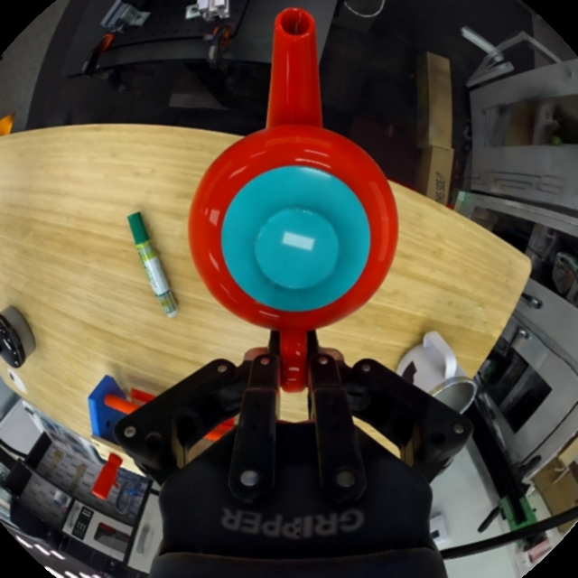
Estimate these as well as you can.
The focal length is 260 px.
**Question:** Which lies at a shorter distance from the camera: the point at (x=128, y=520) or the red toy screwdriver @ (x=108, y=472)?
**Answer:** red toy screwdriver @ (x=108, y=472)

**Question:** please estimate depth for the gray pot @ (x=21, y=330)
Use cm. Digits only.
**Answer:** 30.0

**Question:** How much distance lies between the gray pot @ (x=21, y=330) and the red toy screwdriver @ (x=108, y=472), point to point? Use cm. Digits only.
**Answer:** 33.0

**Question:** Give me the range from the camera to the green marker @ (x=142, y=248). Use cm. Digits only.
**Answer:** 25.3

